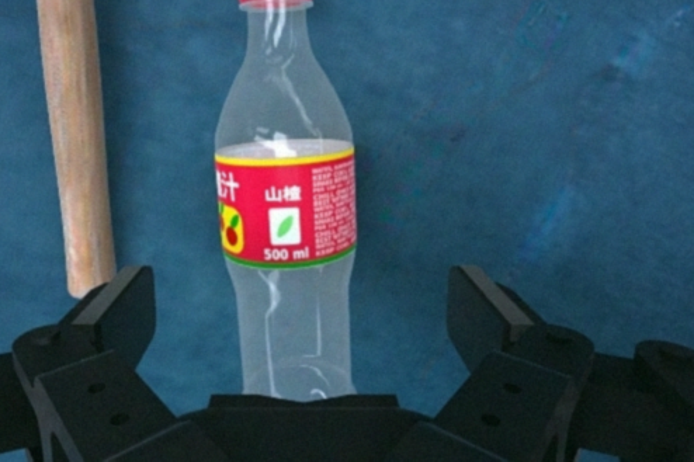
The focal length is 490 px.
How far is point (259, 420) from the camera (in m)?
0.074
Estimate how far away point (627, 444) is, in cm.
9.0
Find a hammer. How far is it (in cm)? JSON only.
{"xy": [70, 6], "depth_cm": 20.2}
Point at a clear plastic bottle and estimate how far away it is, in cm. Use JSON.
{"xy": [270, 179], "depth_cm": 19.3}
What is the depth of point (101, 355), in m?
0.081
